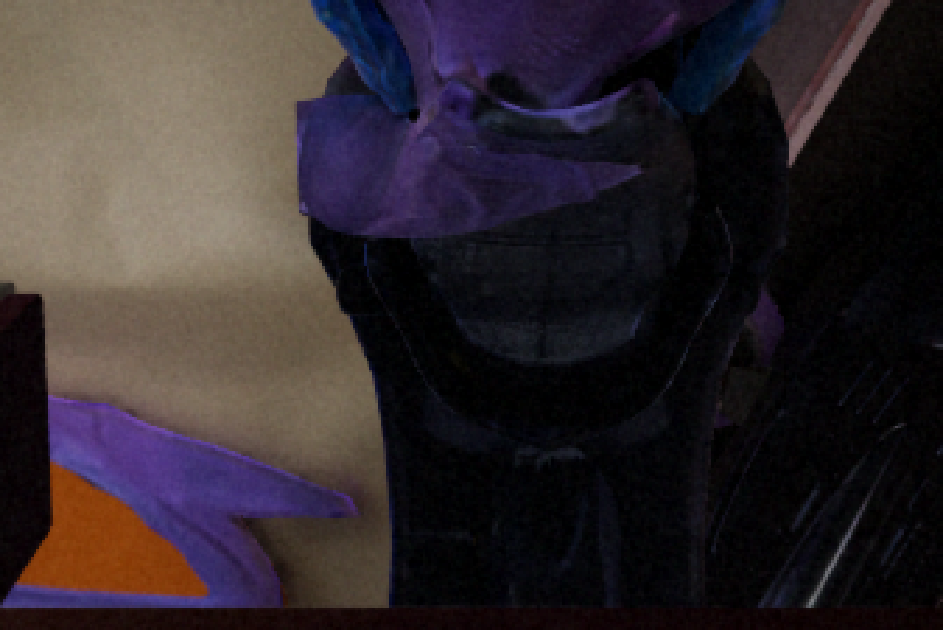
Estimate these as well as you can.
Quick one: fingertip distance to the point at x=591, y=530? Roughly is fine. Answer in a sentence.
Answer:
The straight-line distance between the gripper tips and the point at x=591, y=530 is 6 centimeters.
